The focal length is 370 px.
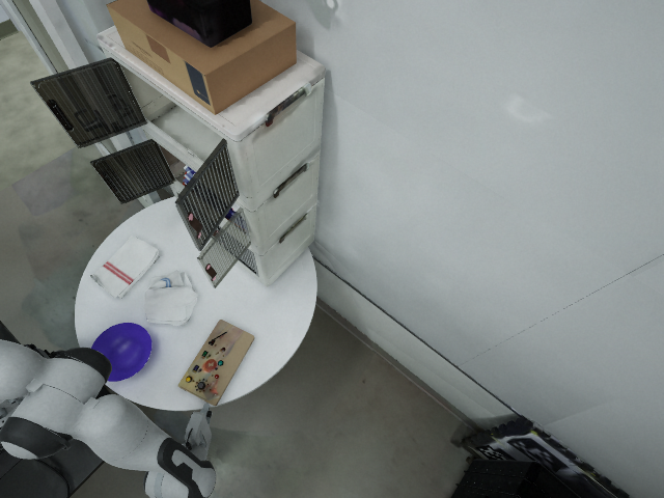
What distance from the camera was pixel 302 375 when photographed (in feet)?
6.69

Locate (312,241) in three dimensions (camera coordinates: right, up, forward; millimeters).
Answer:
(-82, 33, 1584)

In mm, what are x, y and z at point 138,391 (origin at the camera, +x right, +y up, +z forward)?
(-658, -485, 1259)

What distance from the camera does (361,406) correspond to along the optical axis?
1.99 meters

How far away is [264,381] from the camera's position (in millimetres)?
1307

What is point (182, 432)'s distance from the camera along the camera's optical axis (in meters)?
1.86

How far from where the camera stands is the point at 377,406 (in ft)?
6.55

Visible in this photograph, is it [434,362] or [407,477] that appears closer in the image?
[434,362]

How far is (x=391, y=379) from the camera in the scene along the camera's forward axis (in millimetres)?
2069

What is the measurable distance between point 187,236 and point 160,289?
11.59 inches

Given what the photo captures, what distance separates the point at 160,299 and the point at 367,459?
1.30 meters

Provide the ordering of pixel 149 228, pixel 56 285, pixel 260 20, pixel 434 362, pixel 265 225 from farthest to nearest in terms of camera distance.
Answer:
pixel 56 285
pixel 434 362
pixel 149 228
pixel 265 225
pixel 260 20

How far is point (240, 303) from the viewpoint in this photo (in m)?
1.44

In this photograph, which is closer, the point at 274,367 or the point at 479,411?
the point at 274,367

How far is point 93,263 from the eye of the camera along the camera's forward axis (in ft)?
4.81

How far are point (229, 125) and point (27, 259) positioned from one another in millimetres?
2192

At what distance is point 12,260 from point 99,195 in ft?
2.01
